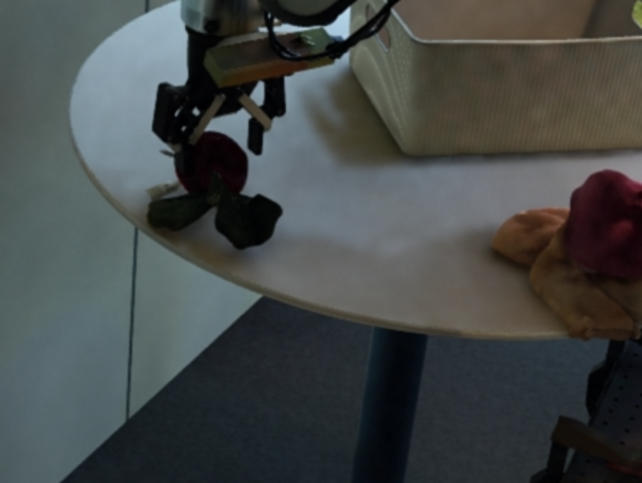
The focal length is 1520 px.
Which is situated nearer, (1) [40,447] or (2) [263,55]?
(2) [263,55]

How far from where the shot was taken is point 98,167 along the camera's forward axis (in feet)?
5.683

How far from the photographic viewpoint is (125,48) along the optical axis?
1.997 m

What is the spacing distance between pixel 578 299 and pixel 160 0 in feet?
4.051

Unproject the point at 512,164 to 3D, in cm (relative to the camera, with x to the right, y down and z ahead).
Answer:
(23.0, -9.3, 183.3)

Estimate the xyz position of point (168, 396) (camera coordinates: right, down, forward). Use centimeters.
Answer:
(-31.2, 31.6, 311.9)

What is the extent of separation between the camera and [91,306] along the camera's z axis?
273.7 cm

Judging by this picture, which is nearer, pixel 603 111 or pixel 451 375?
pixel 603 111

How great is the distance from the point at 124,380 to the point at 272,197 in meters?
1.328

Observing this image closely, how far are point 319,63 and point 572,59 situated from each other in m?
0.377

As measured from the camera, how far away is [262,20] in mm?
1574

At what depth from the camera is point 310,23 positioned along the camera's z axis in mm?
1458

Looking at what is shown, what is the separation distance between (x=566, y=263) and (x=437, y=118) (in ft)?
0.918

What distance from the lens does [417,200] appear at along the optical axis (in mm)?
1740

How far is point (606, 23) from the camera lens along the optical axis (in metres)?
2.058

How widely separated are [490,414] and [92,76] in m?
1.525

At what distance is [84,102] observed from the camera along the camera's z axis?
185.9 centimetres

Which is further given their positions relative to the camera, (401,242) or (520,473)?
(520,473)

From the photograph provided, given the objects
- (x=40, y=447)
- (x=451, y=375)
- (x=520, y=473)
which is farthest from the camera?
(x=451, y=375)

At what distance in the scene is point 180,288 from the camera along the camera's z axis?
3.044m

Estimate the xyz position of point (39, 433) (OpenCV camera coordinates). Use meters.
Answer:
(-0.504, 0.343, 2.727)

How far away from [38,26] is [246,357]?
116.0 centimetres

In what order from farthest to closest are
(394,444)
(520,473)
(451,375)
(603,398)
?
(451,375)
(520,473)
(394,444)
(603,398)
